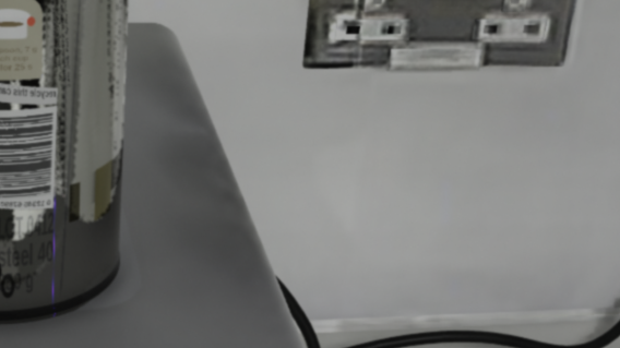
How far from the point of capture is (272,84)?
0.861 m

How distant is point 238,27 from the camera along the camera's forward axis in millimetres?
842

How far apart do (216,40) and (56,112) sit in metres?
0.407

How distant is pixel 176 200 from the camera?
0.541 meters

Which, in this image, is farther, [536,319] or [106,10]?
[536,319]

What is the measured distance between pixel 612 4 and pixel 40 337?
505 millimetres

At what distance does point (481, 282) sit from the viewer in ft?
3.112

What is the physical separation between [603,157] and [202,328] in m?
0.500

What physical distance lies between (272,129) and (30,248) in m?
0.426

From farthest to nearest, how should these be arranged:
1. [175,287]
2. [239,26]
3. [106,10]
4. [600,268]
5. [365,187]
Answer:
[600,268] → [365,187] → [239,26] → [175,287] → [106,10]

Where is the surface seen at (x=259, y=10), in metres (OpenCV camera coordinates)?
(-0.026, -0.085, 0.840)

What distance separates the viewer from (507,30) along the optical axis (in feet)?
2.854

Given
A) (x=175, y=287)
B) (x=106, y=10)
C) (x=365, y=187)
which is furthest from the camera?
(x=365, y=187)

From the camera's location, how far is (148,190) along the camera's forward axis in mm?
546

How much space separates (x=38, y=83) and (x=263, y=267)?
109mm

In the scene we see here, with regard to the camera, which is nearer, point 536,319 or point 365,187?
point 365,187

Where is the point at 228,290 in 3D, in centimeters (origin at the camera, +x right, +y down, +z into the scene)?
(-2.5, 3.5, 49.0)

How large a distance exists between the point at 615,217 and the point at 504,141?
3.59 inches

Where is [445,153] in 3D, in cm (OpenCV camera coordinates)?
(7.6, -1.2, 90.3)

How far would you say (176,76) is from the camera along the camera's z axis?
63.8cm

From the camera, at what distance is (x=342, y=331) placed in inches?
36.95

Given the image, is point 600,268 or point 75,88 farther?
point 600,268

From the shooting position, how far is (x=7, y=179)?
44.3cm
